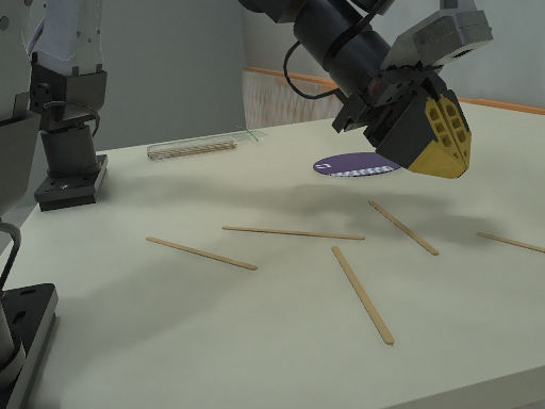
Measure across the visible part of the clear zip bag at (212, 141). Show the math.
Actual size ≈ 20.8 cm
Opposite edges: (148, 156), (261, 131)
Size in the image = √((261 − 148)² + (156 − 131)²) = 116 px
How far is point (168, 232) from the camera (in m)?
0.482
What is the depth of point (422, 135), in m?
0.390
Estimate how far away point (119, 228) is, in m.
0.508
